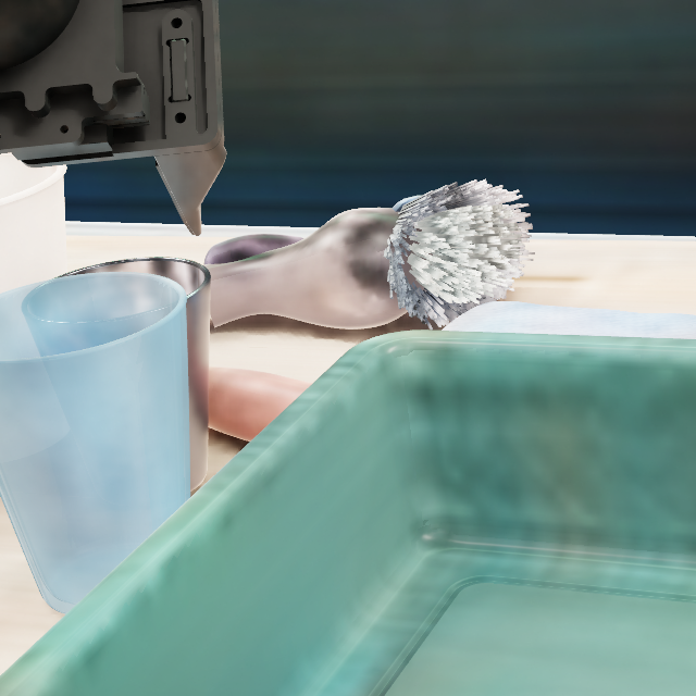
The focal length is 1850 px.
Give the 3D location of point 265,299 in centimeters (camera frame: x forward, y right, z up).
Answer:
(83.2, -3.7, 2.2)

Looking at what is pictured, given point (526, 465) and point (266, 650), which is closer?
point (266, 650)

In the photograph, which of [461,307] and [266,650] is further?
[461,307]

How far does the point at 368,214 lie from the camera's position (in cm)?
81.5

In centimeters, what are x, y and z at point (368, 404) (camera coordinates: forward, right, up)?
(58.5, 0.6, -1.8)

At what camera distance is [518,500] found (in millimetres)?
599

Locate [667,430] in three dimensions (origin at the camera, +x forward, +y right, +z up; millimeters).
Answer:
(569, 98, -25)

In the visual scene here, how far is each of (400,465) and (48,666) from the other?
0.195 meters

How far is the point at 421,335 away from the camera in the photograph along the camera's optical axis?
602 millimetres

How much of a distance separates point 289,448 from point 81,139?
0.353 ft

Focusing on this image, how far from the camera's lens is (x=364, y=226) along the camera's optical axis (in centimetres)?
80.8

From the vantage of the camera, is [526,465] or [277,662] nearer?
[277,662]

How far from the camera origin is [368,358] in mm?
591

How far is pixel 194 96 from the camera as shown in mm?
541

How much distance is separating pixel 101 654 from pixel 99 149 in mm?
161

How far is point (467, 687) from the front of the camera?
0.526 m

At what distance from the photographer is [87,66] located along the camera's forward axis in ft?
1.736

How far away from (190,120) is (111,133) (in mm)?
24

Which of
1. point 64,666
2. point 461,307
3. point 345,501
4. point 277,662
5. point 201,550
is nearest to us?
point 64,666

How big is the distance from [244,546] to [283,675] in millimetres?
43

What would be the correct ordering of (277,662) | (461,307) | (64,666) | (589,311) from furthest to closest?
(461,307), (589,311), (277,662), (64,666)

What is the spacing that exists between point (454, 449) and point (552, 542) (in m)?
0.044

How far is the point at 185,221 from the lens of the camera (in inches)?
23.81
